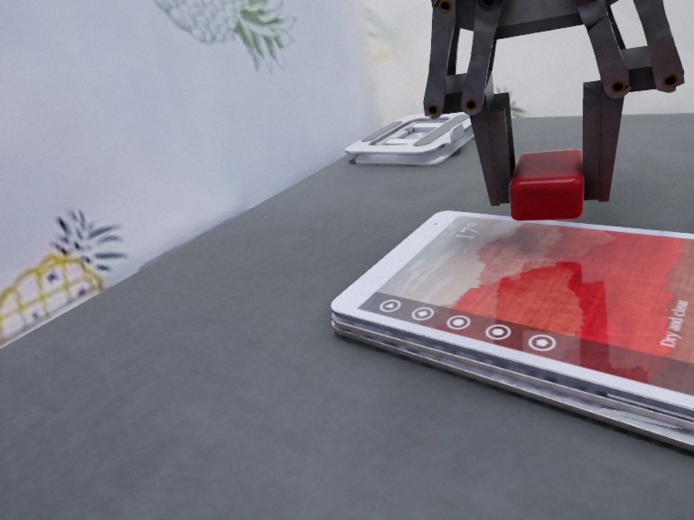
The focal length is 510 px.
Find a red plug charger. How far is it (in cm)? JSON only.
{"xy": [560, 198], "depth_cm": 25.4}
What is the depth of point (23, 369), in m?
0.329
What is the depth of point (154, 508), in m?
0.210
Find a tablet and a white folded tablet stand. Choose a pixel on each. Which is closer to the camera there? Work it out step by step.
Tablet: pixel (587, 309), depth ~ 23.5 cm
White folded tablet stand: pixel (426, 149), depth ~ 51.2 cm
Compare the depths: 23.5 < 51.2
Closer: tablet
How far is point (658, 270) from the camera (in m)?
0.250
